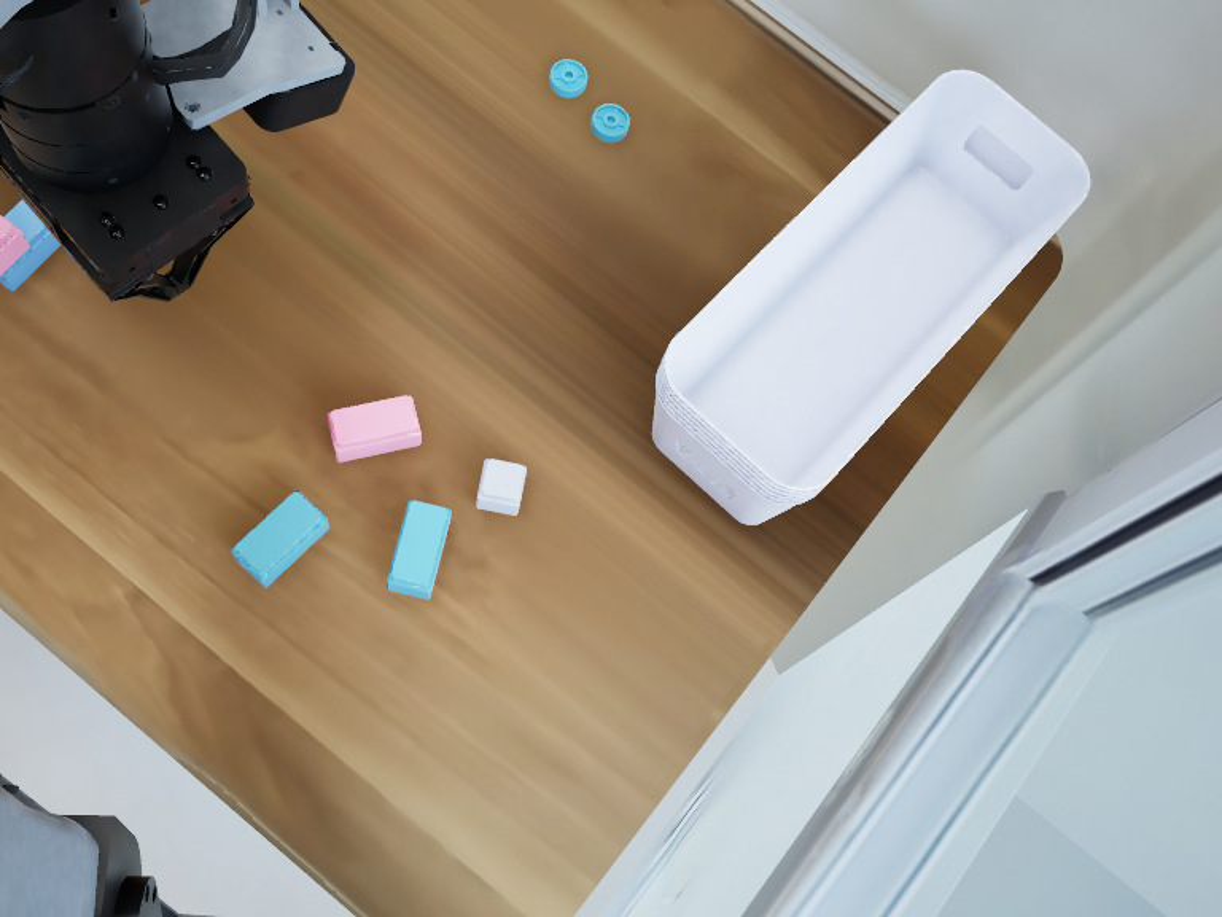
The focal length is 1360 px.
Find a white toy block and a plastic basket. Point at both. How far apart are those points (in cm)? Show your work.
White toy block: at (494, 478), depth ≈ 62.3 cm
Plastic basket: at (847, 266), depth ≈ 68.2 cm
Difference in the image plane ≈ 20.2 cm
Depth difference = 68.2 - 62.3 = 5.9 cm
Straight-line distance = sqrt(difference in the image plane^2 + depth difference^2) = sqrt(20.2^2 + 5.9^2) = 21.0 cm
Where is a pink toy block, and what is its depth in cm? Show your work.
Location: (398, 416)
Edges: (331, 437), (418, 418)
Size in the image = sqrt((418 - 331)^2 + (437 - 418)^2) = 89 px
True size ≈ 4.1 cm
Depth = focal length * true size / size in the image = 1360 * 4.1 / 89 = 62.7 cm
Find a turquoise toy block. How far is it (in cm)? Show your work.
Location: (255, 556)
Edges: (246, 570), (315, 506)
Size in the image = sqrt((315 - 246)^2 + (570 - 506)^2) = 94 px
True size ≈ 4.1 cm
Depth = focal length * true size / size in the image = 1360 * 4.1 / 94 = 59.3 cm
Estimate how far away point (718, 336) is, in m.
0.63
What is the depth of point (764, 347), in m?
0.66
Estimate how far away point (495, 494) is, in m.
0.62
